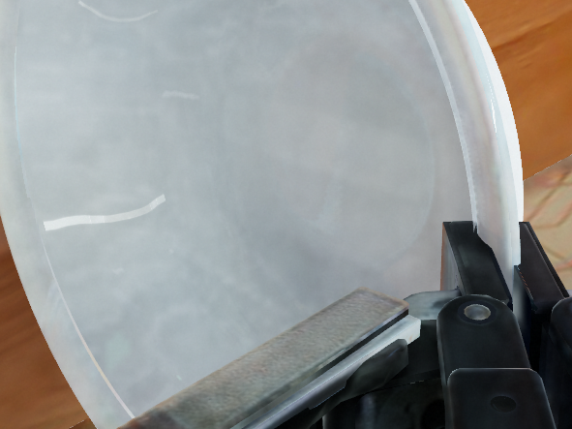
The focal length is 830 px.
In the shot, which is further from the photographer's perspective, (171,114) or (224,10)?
(171,114)

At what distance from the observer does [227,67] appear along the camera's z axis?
11.34 inches

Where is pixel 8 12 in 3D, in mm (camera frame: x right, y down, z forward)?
(-86, -63, 268)

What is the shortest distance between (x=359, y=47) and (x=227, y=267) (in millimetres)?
98

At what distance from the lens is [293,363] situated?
0.351ft

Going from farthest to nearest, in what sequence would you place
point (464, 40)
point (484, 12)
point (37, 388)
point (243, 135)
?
point (484, 12), point (37, 388), point (243, 135), point (464, 40)

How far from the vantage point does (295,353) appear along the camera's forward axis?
0.11m

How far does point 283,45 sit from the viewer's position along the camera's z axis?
0.889ft

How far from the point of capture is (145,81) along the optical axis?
0.29 meters

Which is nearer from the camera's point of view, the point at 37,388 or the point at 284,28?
the point at 284,28

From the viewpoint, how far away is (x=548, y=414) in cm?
9.5

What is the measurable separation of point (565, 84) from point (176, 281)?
328 millimetres

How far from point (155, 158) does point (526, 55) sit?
283mm

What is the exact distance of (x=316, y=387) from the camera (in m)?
0.11

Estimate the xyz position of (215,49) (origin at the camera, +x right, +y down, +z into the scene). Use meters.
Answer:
(-0.024, -0.056, 0.287)

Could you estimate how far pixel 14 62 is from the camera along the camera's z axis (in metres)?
0.28

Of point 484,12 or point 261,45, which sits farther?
point 484,12

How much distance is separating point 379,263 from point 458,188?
0.04m

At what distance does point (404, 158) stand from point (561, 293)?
4.52 inches

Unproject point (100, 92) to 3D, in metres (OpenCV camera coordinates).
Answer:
(-0.063, -0.042, 0.290)

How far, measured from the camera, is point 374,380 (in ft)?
0.37

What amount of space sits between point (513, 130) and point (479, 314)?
7.6cm

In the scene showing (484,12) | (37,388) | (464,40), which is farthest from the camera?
(484,12)
